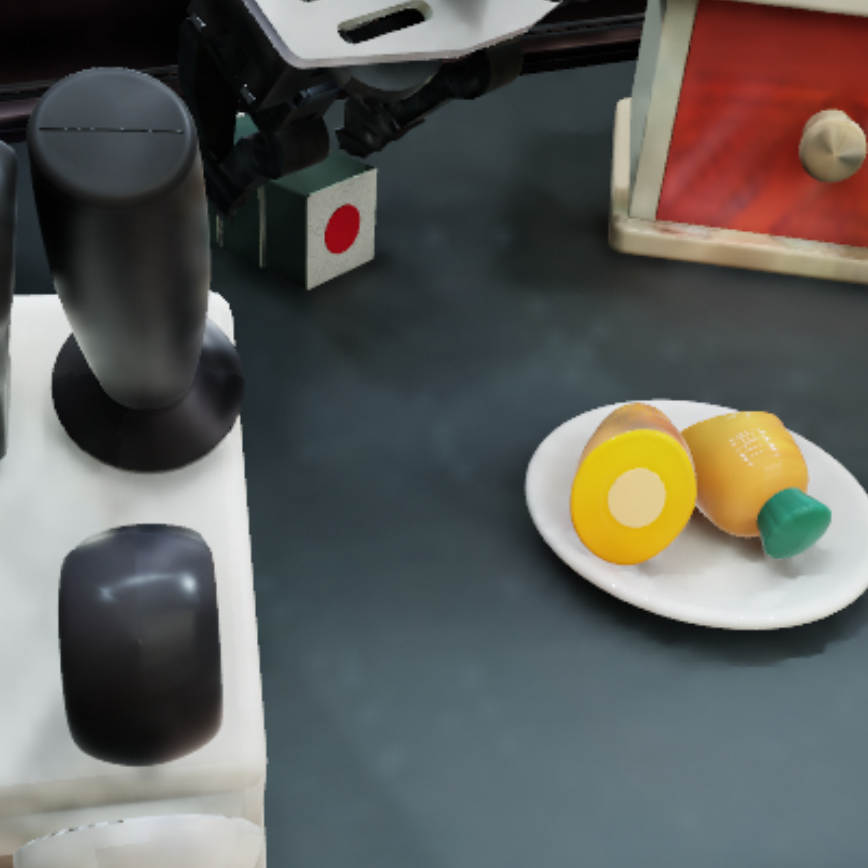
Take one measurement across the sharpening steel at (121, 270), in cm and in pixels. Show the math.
True size ≈ 1.5 cm
Opposite edges: (52, 278), (209, 262)
Size in pixels = √((209 - 52)² + (278 - 262)²) = 158 px
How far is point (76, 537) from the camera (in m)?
0.144
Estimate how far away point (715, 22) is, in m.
0.433
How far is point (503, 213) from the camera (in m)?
0.506
